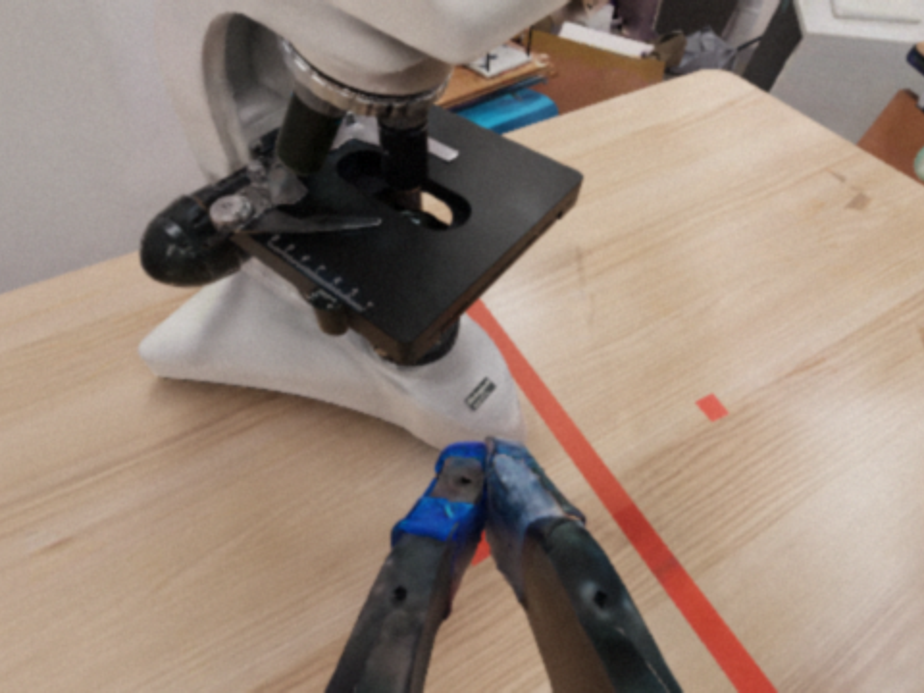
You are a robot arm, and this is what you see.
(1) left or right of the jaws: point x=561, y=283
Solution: right
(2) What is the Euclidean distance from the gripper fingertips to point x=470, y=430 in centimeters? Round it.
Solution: 21
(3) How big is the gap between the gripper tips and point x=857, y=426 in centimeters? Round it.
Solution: 41
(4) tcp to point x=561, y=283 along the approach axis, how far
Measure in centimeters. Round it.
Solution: 30
